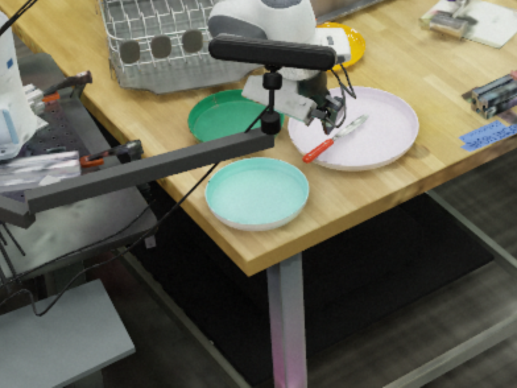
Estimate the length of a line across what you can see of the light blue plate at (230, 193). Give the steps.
True size ≈ 18.4 cm
Edge pixels: (204, 194), (308, 194)
Size in pixels = 308 − 204 = 104 px
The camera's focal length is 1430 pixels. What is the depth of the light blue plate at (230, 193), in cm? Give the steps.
Depth = focal length × true size ÷ size in pixels = 1430 × 18.4 ÷ 104 = 253.0 cm
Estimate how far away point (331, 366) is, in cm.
320.8
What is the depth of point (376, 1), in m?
3.03
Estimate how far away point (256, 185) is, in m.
2.58
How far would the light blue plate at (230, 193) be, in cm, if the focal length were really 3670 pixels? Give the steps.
Depth = focal length × true size ÷ size in pixels = 3670 × 18.4 ÷ 104 = 649.3 cm
